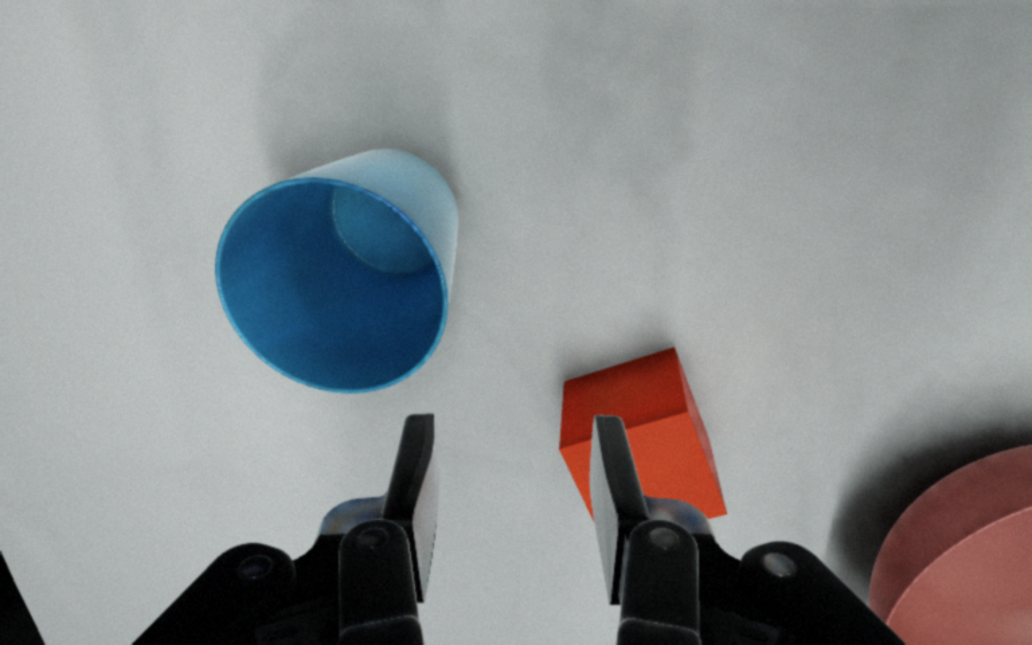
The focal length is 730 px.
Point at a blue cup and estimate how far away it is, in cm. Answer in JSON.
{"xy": [374, 304], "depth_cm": 30.0}
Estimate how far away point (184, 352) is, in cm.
35.7
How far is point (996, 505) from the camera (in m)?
0.282
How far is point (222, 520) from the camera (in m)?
0.404
